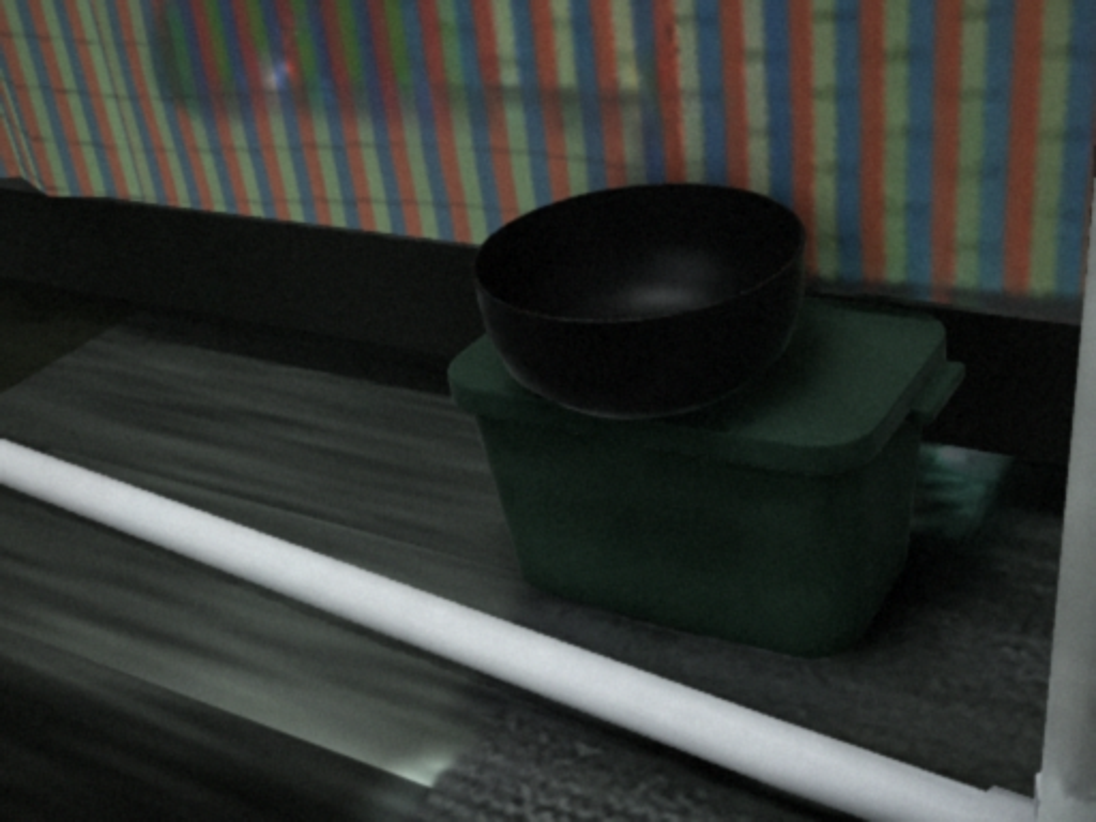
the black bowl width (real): 167 millimeters.
